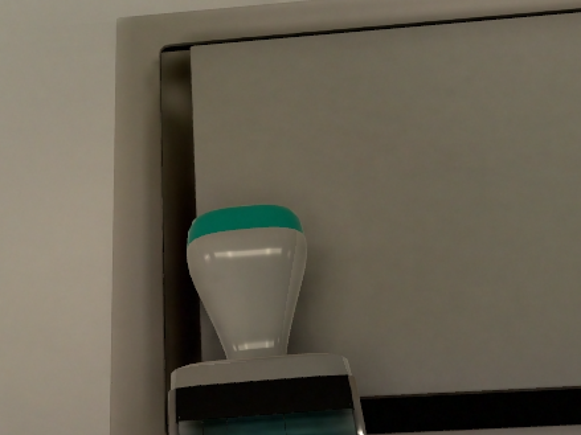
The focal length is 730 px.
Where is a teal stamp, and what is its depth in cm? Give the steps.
Location: (271, 411)
Opposite edges: (169, 390), (357, 386)
Size in the image = √((357 - 169)² + (390 - 386)²) = 188 px
Physical size ≈ 3.7 cm
Depth = focal length · physical size / size in the image = 730 · 3.7 / 188 = 14.4 cm
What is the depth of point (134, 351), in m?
0.175
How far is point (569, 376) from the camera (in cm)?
16.2
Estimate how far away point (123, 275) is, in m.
0.183
